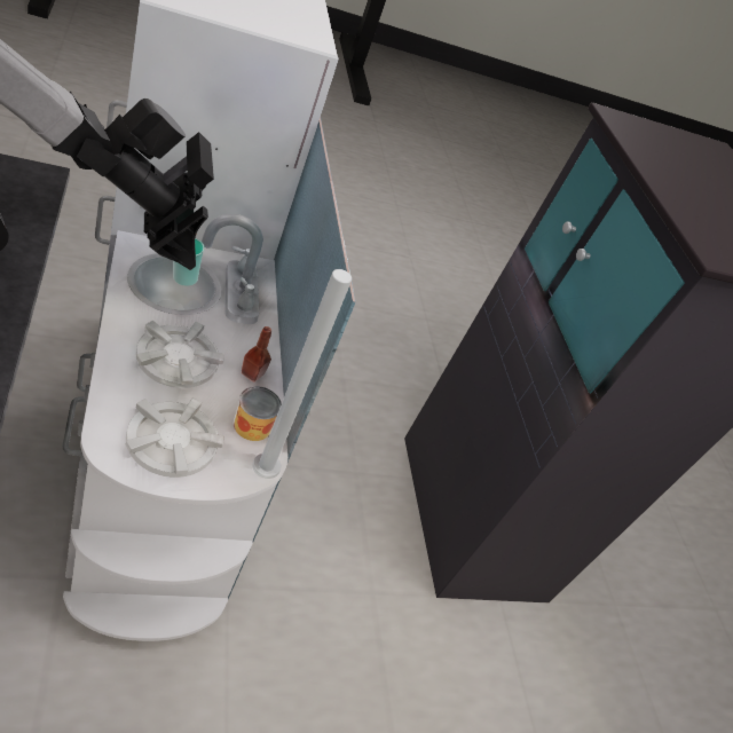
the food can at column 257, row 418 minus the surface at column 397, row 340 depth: -1.11 metres
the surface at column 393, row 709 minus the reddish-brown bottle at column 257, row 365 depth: 0.24 metres
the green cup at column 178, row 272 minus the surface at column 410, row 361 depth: -0.97 metres
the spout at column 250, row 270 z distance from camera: 1.30 metres
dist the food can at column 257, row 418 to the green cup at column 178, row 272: 0.28 metres
